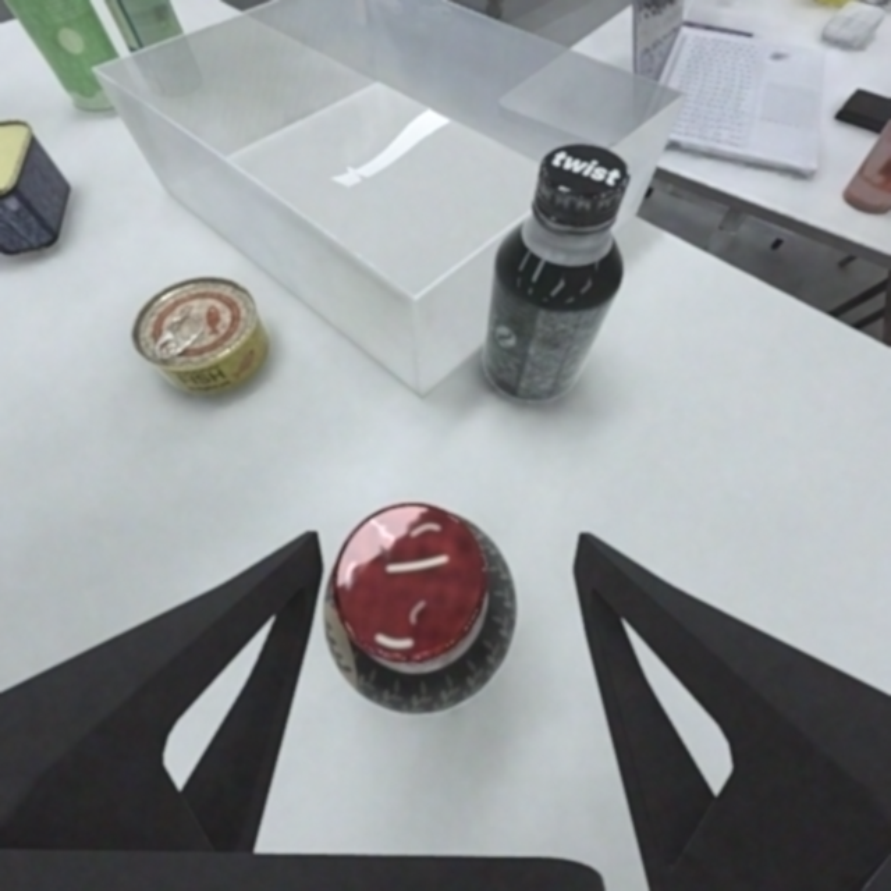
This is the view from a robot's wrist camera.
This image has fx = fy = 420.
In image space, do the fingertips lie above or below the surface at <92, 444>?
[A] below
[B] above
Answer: [A]
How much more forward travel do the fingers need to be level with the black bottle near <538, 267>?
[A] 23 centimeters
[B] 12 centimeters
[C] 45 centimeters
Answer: [B]
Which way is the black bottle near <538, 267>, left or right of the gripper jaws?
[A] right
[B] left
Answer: [A]
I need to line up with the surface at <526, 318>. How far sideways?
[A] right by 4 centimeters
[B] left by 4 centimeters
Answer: [A]
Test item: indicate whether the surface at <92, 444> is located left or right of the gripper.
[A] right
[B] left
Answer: [B]
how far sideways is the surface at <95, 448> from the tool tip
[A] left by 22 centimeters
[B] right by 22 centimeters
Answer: [A]
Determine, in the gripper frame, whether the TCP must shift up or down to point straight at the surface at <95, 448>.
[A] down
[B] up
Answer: [A]
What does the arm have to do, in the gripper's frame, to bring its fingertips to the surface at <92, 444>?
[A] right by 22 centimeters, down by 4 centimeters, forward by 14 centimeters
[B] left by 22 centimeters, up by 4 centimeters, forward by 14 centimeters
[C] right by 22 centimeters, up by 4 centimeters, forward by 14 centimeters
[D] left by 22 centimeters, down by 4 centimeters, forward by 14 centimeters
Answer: [D]
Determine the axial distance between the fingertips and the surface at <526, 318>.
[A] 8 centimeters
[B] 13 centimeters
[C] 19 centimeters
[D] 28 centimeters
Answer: [B]
